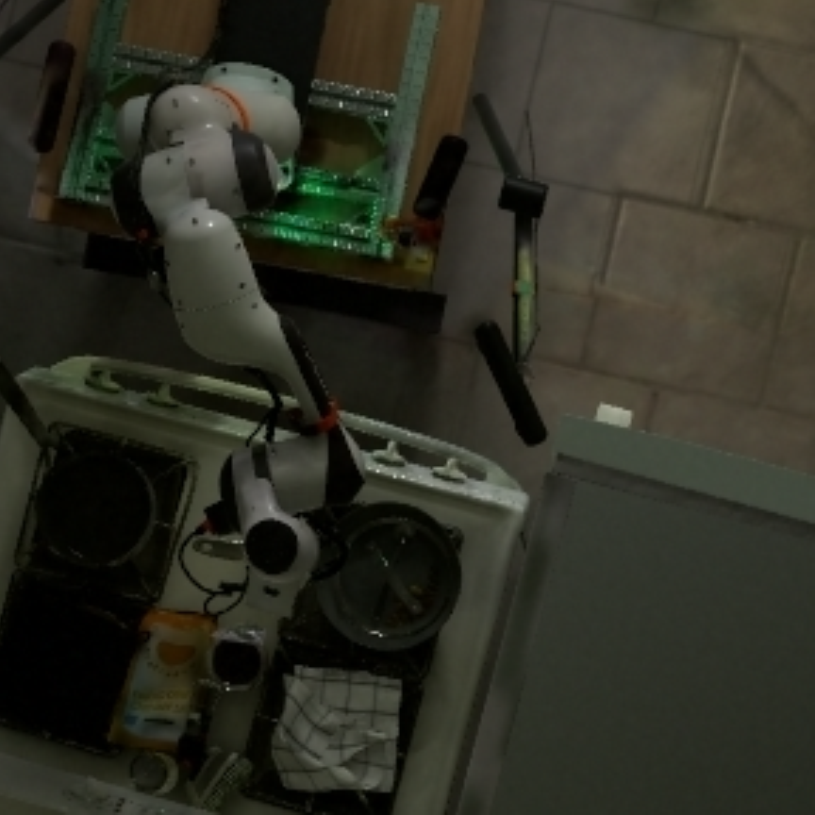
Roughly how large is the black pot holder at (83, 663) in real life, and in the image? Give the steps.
Real span: about 17.4 cm
Opposite edges: (41, 726), (89, 611)
Span in pixels = sqrt((89 - 41)^2 + (726 - 611)^2) = 125 px
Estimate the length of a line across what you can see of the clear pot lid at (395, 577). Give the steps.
Real span: about 17.0 cm
Opposite edges: (376, 636), (414, 520)
Span in pixels = sqrt((414 - 376)^2 + (636 - 520)^2) = 122 px
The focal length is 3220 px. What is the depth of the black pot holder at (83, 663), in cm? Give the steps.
Depth = focal length * real span / span in pixels = 3220 * 17.4 / 125 = 448.2 cm
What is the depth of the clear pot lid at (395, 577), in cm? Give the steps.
Depth = focal length * real span / span in pixels = 3220 * 17.0 / 122 = 448.7 cm
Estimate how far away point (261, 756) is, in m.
4.572
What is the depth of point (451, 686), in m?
4.536
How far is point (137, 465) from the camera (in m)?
4.640
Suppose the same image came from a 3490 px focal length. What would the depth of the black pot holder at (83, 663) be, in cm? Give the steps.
Depth = focal length * real span / span in pixels = 3490 * 17.4 / 125 = 485.8 cm
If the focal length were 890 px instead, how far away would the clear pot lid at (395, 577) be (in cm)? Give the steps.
Depth = focal length * real span / span in pixels = 890 * 17.0 / 122 = 124.0 cm
